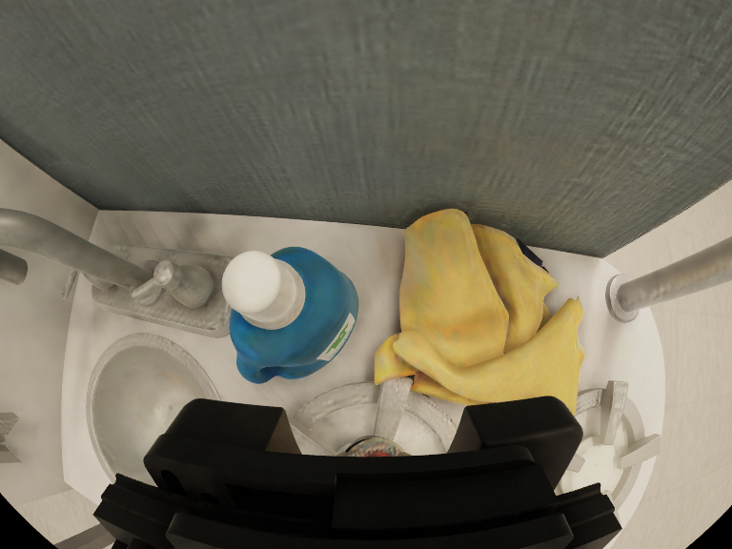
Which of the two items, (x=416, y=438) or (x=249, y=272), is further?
(x=416, y=438)

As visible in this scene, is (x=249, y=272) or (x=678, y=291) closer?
(x=249, y=272)

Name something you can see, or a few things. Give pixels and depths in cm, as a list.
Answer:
- yellow cloth (462, 317): 18.5 cm
- tap handle (185, 287): 17.5 cm
- spout (40, 235): 9.7 cm

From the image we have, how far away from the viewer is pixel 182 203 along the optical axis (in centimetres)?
22.1

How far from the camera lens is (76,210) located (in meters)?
0.213

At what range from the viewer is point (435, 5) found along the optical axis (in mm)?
66

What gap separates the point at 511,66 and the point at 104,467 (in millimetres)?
382

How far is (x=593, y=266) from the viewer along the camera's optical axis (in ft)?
0.713

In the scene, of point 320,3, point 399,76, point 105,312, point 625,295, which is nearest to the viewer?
point 320,3

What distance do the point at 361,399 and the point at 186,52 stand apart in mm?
202

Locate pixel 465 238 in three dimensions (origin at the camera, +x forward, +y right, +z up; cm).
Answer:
(17.2, 5.6, 2.0)

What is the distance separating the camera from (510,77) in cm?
8.7

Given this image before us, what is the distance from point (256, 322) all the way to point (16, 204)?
26.0cm

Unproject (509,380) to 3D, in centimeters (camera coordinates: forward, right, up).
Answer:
(16.7, 8.4, -6.3)

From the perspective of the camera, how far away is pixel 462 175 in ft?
0.498

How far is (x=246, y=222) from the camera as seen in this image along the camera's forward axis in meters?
0.233

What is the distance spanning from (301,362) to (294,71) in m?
0.117

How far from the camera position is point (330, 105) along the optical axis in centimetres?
11.5
